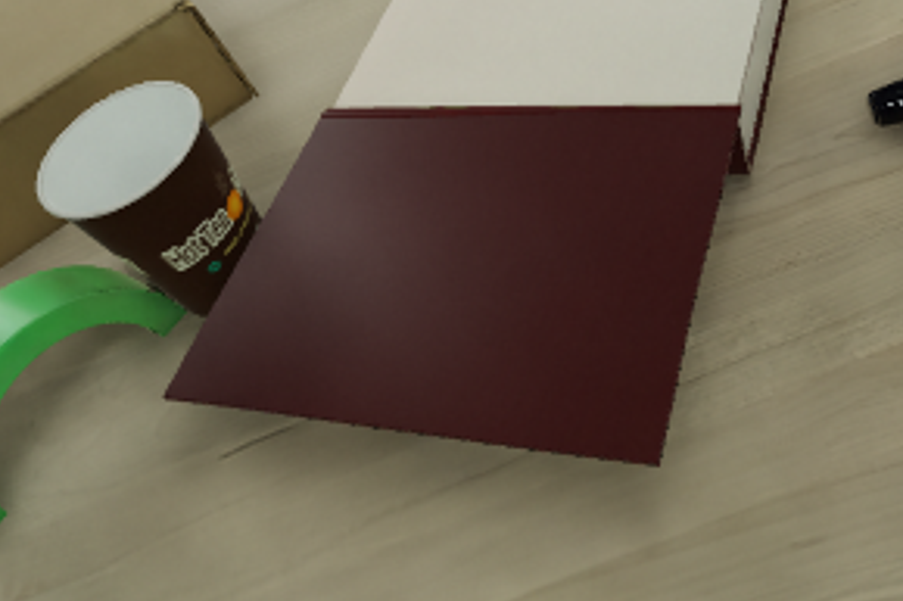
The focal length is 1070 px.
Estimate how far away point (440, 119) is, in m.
0.572
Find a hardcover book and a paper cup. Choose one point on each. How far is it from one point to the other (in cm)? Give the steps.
Hardcover book: at (562, 250), depth ≈ 48.4 cm
Paper cup: at (104, 175), depth ≈ 56.8 cm
Gap across the image ≈ 24.5 cm
Depth gap = 56.8 - 48.4 = 8.4 cm
Total distance = √(gap across the image² + depth gap²) = √(24.5² + 8.4²) = 25.9 cm
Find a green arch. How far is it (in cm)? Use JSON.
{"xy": [76, 300], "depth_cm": 53.4}
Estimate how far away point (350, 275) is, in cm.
51.4
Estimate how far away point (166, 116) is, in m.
0.568
